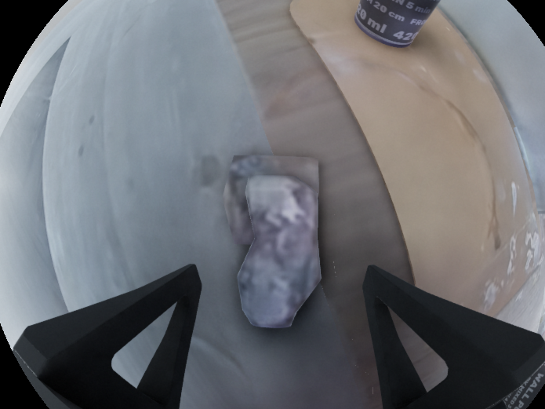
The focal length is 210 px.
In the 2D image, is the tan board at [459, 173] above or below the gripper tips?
above
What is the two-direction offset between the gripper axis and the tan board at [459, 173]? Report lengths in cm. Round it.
right by 15 cm, up by 4 cm
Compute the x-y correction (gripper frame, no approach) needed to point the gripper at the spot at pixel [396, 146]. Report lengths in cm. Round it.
right by 8 cm, up by 5 cm
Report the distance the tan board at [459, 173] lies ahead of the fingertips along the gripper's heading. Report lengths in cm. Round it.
7 cm
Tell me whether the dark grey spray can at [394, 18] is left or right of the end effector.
right
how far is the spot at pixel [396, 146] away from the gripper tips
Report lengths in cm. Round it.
12 cm
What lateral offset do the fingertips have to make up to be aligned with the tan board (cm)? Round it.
right by 15 cm
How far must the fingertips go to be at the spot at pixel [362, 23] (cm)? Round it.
22 cm
